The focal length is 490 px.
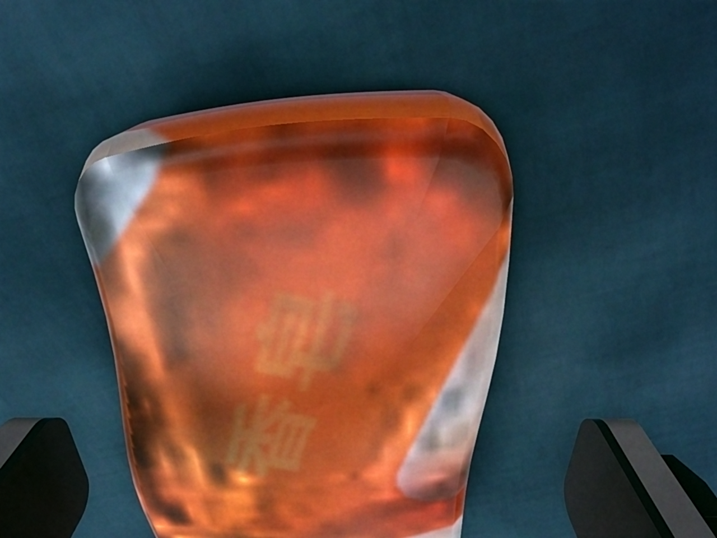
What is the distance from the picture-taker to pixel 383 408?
0.074 m

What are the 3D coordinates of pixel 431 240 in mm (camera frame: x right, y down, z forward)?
(9, -4, 62)

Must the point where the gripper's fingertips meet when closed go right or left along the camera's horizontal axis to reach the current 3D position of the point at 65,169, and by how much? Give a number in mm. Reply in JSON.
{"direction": "left", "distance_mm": 44}

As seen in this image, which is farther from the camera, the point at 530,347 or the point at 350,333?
the point at 530,347

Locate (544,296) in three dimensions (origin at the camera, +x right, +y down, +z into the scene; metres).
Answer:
(0.036, 0.005, 0.095)

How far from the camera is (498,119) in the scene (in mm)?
80

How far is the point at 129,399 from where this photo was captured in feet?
0.243

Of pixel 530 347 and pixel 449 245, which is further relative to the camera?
pixel 530 347

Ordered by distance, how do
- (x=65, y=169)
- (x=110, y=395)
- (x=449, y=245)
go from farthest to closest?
1. (x=110, y=395)
2. (x=65, y=169)
3. (x=449, y=245)

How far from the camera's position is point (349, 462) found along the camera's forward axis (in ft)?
0.259

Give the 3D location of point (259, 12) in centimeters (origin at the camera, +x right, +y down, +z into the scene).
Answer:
(-1.5, -3.8, 7.3)

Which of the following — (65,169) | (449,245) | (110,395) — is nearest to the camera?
(449,245)

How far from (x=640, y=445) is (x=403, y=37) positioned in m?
0.070

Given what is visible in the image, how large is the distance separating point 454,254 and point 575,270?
0.137 ft

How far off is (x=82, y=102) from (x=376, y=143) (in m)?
0.053

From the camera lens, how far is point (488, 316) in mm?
67

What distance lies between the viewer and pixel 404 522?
0.086m

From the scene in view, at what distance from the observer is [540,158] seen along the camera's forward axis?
8.3 cm

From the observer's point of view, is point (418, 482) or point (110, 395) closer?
point (418, 482)

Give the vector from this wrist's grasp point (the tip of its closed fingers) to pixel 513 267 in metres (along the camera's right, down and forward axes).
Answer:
(0.035, -0.029, 0.003)

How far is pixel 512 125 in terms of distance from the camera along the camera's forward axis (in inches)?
3.16

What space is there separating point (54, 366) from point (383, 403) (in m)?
0.074

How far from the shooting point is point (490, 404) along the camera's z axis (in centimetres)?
10.8

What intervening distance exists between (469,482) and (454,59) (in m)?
0.096

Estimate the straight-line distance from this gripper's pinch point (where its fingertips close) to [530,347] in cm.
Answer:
4.5

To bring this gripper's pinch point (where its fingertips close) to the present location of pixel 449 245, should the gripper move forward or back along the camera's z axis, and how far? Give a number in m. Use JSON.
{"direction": "back", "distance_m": 0.028}
